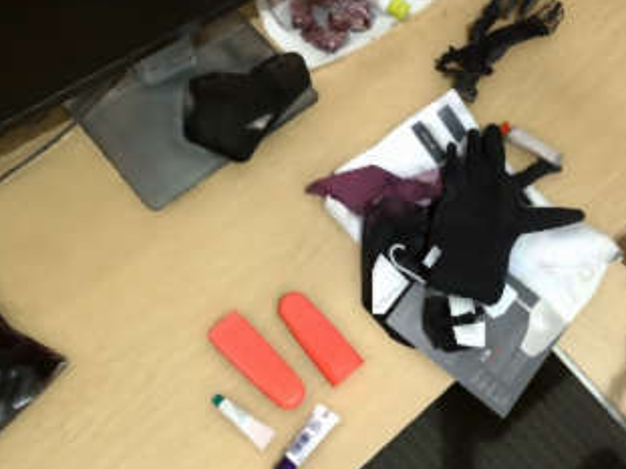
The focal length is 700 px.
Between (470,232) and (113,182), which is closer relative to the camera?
(470,232)

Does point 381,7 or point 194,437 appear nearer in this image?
point 194,437

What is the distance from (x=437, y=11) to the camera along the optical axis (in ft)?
3.030

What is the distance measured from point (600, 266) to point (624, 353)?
0.119 meters

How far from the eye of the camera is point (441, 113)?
0.834 meters

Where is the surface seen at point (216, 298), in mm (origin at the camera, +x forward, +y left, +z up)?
(762, 104, -69)

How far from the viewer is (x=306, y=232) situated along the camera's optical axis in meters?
0.795

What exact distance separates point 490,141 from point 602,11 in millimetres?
288

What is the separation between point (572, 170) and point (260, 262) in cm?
38.7

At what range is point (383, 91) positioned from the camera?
872 mm

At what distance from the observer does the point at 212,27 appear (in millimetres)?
892

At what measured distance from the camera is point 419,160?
2.709 feet

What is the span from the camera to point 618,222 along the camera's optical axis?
81.6 cm

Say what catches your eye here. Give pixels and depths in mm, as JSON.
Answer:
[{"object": "white tube", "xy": [306, 443], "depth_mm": 693}, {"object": "black strap", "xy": [496, 47], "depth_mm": 886}, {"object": "black glove", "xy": [486, 192], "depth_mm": 779}]

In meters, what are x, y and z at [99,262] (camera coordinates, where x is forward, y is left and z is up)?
(0.772, 0.234, -0.031)

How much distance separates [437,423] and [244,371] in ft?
2.820

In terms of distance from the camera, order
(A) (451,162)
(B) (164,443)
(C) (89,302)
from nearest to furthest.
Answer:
(B) (164,443) → (C) (89,302) → (A) (451,162)

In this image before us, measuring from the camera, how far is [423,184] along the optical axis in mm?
801
